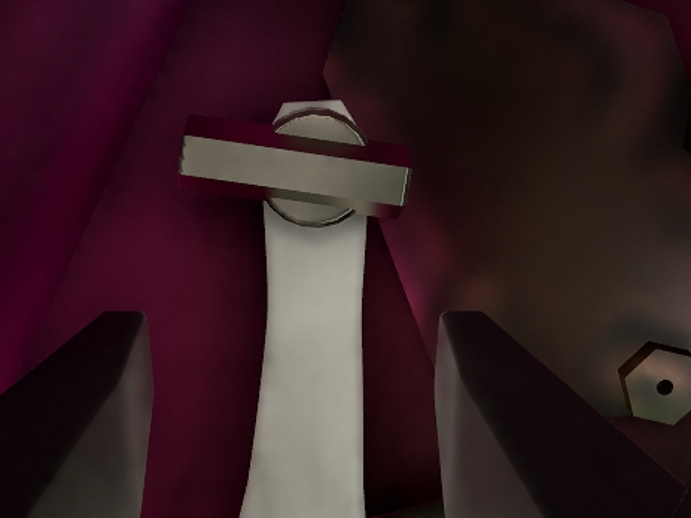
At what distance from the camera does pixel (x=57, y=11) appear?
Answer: About 0.087 meters
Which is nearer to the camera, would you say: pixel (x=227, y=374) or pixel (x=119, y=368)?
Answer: Pixel (x=119, y=368)
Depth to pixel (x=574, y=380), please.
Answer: About 0.129 meters
